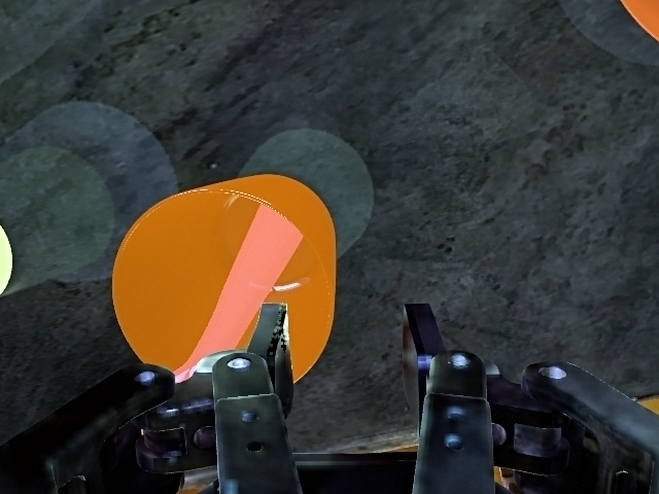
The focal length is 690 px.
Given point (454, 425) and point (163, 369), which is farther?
point (163, 369)

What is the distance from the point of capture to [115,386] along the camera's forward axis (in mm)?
140

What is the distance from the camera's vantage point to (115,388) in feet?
0.455

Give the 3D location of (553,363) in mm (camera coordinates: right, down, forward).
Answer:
(48, 25, 147)

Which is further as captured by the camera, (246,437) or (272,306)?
(272,306)

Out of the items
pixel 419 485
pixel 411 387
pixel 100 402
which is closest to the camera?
pixel 419 485

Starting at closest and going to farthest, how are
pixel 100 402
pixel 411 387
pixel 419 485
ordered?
1. pixel 419 485
2. pixel 100 402
3. pixel 411 387

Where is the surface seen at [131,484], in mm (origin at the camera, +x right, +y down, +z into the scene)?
(-41, 50, 145)

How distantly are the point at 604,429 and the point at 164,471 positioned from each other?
0.287 ft

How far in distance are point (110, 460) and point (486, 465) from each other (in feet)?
0.251

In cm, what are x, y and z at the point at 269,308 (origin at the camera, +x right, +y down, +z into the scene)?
(-1.6, 1.7, 18.7)

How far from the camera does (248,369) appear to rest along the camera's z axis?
146 mm

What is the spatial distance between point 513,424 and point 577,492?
18mm

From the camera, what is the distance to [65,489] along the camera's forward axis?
0.422ft

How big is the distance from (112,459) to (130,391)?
15mm

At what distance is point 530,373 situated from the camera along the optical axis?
14.3 cm

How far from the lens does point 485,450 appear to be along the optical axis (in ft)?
0.359

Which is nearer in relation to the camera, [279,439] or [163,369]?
[279,439]

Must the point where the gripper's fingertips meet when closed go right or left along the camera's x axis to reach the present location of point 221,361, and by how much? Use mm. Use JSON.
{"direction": "left", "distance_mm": 28}

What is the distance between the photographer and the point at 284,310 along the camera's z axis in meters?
0.186

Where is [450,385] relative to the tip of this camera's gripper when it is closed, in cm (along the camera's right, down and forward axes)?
(1.9, 0.3, -5.8)

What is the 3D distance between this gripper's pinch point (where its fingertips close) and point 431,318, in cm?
2.8

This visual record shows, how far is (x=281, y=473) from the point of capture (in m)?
0.105

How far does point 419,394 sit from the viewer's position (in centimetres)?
15.9

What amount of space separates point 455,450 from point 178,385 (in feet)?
0.222

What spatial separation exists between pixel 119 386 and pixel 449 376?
0.067 meters
